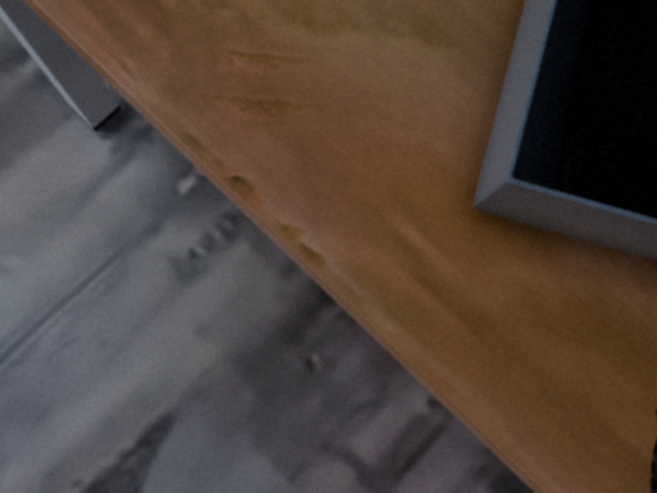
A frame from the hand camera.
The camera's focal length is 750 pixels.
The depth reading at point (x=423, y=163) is 13 in.
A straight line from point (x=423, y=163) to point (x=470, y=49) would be 2 in long.
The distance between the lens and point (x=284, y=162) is 13 in.
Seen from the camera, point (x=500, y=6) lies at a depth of 14 in.
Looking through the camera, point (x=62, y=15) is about 14 in away.
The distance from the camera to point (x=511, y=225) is 13 in.
